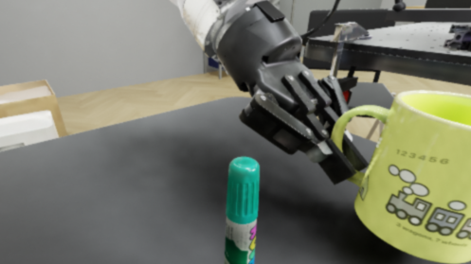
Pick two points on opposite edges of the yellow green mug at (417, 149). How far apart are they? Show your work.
True size ~ 12.3 cm
Edge pixels: (417, 89), (417, 257)
Size in the image = 257 - 89 = 168 px
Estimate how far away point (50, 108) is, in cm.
152.5
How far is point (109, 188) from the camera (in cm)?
32.3
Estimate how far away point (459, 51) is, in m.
0.379
